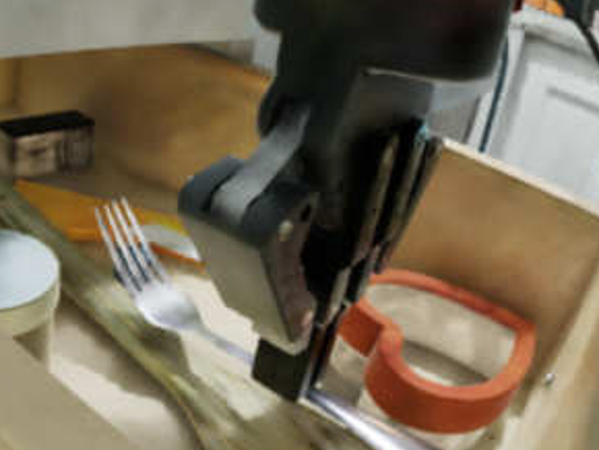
Q: What is the distance between the camera and the wooden spoon seen at (x=230, y=428)?
A: 23.3 cm from the camera.
Q: Estimate the real-world distance between the fork seen at (x=405, y=444) and the spot at (x=352, y=337).
A: Looks like 7.8 cm.
Q: Compared with the spot at (x=505, y=304), is the fork seen at (x=405, y=444) closer to the camera?
A: Yep
Q: please estimate depth for the spot at (x=496, y=428)
A: The camera is 28.6 cm from the spot at (x=496, y=428).
Q: What depth does the camera see the spot at (x=405, y=81) at?
A: 17.7 cm from the camera.
